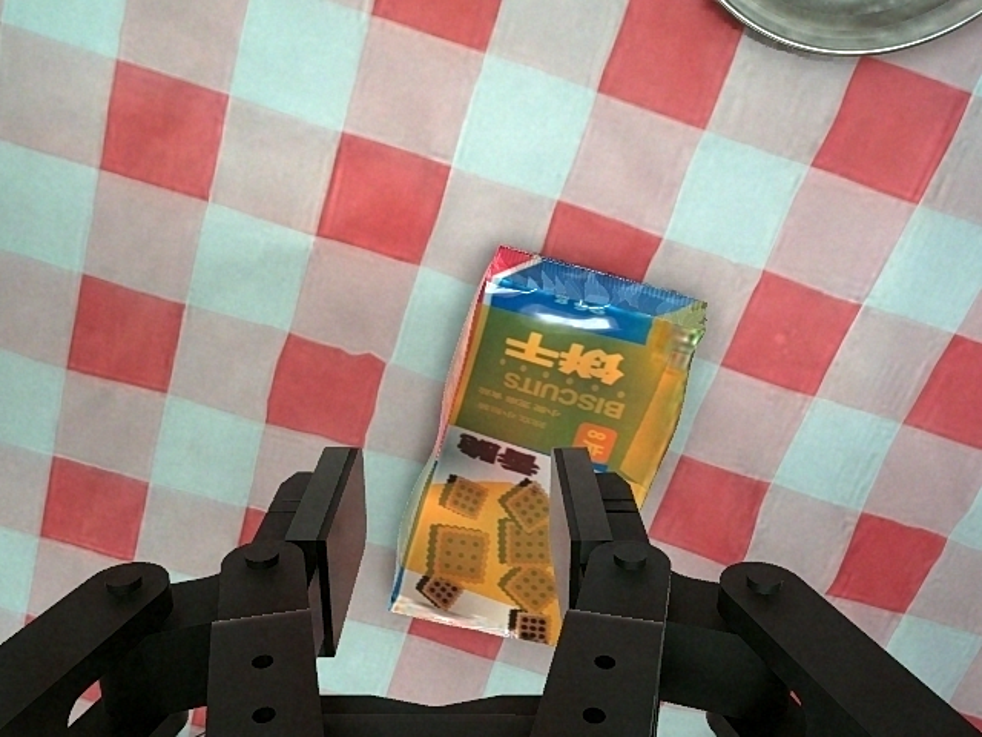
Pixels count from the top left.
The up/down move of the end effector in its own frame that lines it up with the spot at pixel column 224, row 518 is 108 millimeters down.
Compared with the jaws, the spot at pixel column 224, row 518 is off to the left.
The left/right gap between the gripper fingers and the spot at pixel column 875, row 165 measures 143 millimeters to the right.
